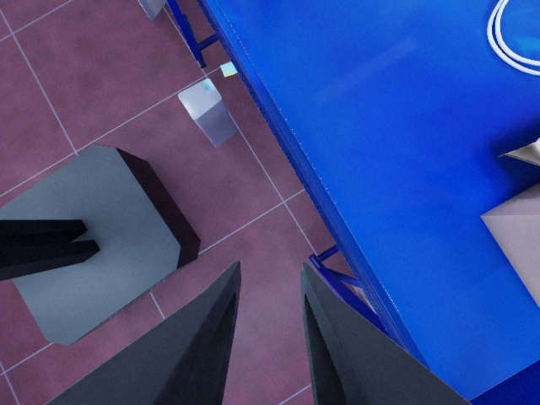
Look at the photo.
**need to line up on point <207, 0>, how much each way
a. left 3.3 inches / down 7.7 inches
b. right 3.3 inches / down 7.7 inches
c. right 3.3 inches / up 7.7 inches
d. left 3.3 inches / up 7.7 inches**
d

**What is the depth gap between the gripper fingertips and point <499, 334>, along the approach direction only?
a. 3.5 inches
b. 9.1 inches
c. 2.2 inches
d. 5.6 inches**
c

**How far ahead, along the approach direction, is point <365, 40> from the gripper fingers?
a. 8.6 inches
b. 4.8 inches
c. 2.7 inches**
a

**Point <499, 334>, left or right of the fingertips, and how much?
a. right 9.2 inches
b. left 9.2 inches**
a

**Q: lateral offset of point <365, 40> from the end effector's fingertips.
a. right 4.2 inches
b. left 4.2 inches**
a

